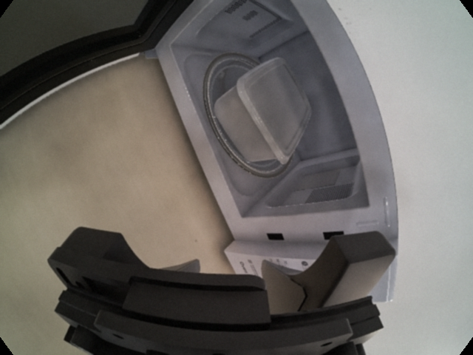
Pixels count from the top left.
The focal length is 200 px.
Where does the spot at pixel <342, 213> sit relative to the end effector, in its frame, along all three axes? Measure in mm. right 115 millimetres, then up 17 millimetres, then forward 42 millimetres
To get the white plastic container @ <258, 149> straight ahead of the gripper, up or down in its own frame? up
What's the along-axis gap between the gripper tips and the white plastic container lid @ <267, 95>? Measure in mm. 178 millimetres
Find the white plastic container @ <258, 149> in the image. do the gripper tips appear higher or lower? lower
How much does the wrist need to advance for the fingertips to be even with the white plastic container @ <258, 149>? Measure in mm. 156 millimetres
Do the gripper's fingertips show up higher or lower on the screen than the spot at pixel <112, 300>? higher
